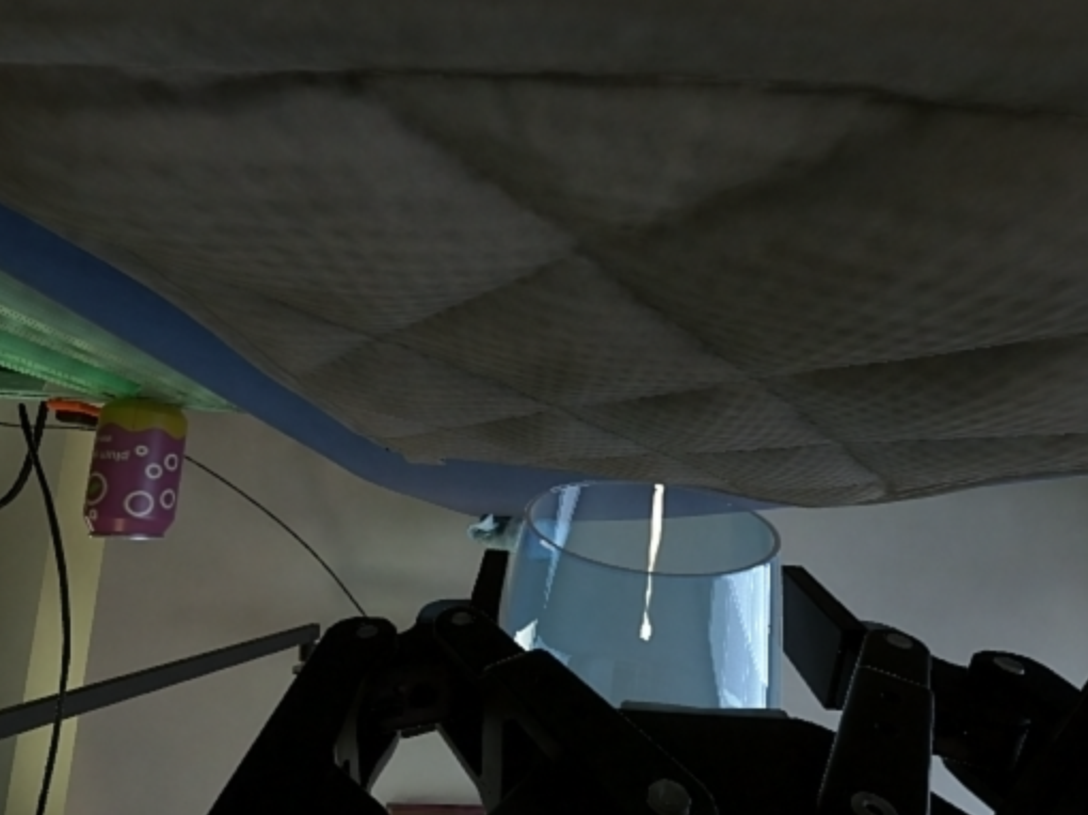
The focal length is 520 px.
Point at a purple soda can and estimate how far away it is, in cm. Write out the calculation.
Position in the image: (137, 442)
Edge pixels: (125, 539), (145, 401)
Span in pixels = √((145 - 125)² + (539 - 401)²) = 139 px
Actual span ≈ 11.6 cm
Distance = focal length · actual span / span in pixels = 520 · 11.6 / 139 = 43.4 cm
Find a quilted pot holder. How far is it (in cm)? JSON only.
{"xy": [299, 124], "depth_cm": 4.5}
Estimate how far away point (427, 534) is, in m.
1.01
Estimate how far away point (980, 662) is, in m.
0.10
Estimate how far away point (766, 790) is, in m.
0.07
